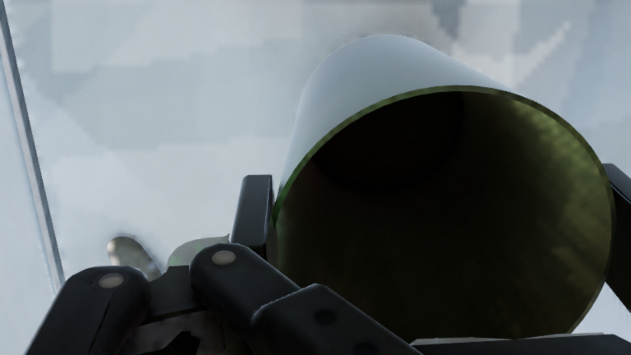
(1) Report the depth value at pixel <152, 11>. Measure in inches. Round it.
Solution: 10
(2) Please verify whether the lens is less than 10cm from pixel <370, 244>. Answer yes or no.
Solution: No.
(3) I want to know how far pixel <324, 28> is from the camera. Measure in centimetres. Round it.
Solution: 25
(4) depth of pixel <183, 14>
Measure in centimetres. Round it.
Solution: 25
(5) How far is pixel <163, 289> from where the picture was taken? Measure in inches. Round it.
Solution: 5
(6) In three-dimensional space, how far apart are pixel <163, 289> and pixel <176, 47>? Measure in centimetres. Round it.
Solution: 16
